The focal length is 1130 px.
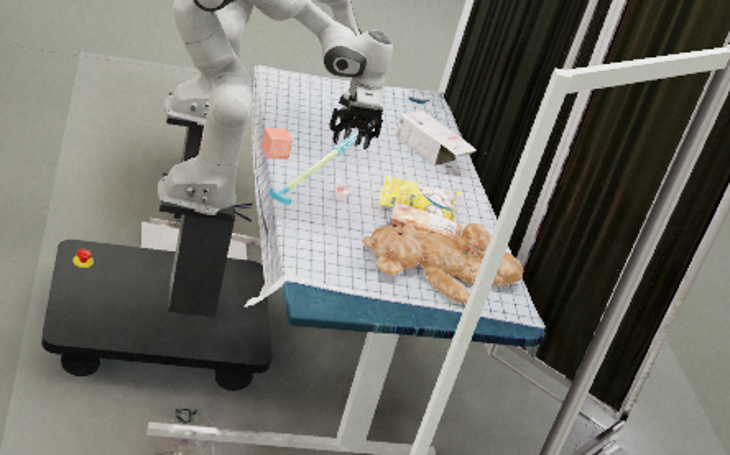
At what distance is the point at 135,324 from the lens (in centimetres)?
356.0

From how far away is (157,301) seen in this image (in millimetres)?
3680

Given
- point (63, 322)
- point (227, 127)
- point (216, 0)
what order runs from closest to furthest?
point (216, 0) → point (227, 127) → point (63, 322)

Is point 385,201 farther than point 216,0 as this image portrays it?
Yes

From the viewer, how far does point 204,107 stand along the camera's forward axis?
3535mm

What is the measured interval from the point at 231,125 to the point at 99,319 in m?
0.95

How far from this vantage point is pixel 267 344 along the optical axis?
363.0 cm

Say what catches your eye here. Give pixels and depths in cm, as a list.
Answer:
- white light bulb box (418, 133): 371.8 cm
- brown teddy bear (452, 252): 314.5 cm

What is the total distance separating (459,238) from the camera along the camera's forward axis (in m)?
3.26

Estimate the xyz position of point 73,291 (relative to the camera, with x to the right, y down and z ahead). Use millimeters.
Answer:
(-943, 207, 3623)

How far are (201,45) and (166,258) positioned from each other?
1183mm

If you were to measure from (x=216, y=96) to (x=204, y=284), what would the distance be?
62.8cm

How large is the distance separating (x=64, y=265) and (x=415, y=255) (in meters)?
1.29

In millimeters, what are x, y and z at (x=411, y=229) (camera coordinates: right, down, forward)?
(130, 5, 3142)

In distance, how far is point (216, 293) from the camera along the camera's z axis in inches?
130.58

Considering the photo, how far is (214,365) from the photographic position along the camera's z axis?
3515 millimetres

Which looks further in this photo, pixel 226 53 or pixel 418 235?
pixel 418 235

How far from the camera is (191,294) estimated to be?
331.1cm
